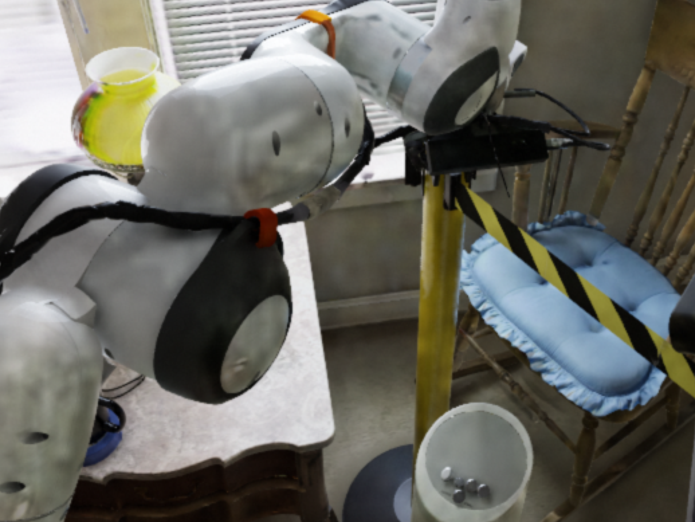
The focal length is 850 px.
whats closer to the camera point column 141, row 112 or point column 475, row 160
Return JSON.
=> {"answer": "point column 475, row 160"}
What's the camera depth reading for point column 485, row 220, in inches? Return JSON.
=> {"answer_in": 43.7}
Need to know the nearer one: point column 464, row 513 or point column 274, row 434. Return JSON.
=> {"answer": "point column 464, row 513"}
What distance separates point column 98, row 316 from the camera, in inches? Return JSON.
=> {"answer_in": 21.1}
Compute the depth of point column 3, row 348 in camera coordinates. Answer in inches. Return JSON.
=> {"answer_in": 19.0}
